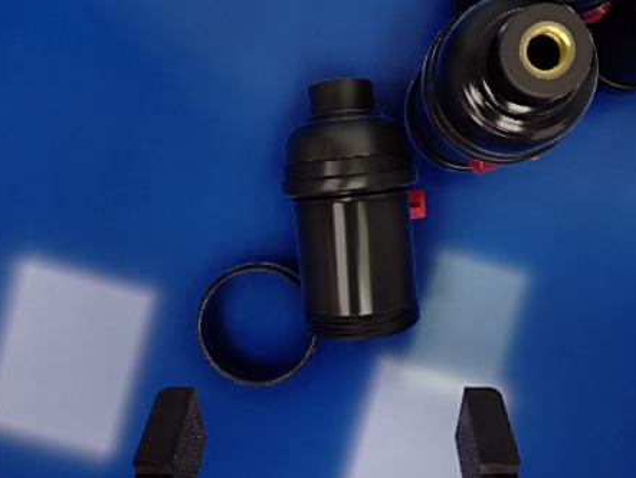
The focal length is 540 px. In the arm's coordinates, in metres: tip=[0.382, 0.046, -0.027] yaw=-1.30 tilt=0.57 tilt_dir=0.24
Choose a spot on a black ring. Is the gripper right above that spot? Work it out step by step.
Black ring: pixel (202, 326)
Going straight down, the gripper lands at: (331, 346)
Gap right in the image ≈ -0.042 m
Gap up in the image ≈ 0.010 m
Image right, in the arm's axes = (cos(yaw), sin(yaw)) = (cos(-1.30), sin(-1.30)) = (0.267, -0.964)
Image up, in the arm's axes = (-sin(yaw), cos(yaw)) = (0.964, 0.267)
Move = gap right × image right + gap up × image up = -0.042 × (0.267, -0.964) + 0.010 × (0.964, 0.267) = (-0.002, 0.043) m
New position = tip + move = (0.382, 0.046) + (-0.002, 0.043) = (0.380, 0.089) m
Distance to move = √((-0.002)² + 0.043²) = 0.043 m
Lined up (within 0.02 m)? 0.043 ≥ 0.02, so no
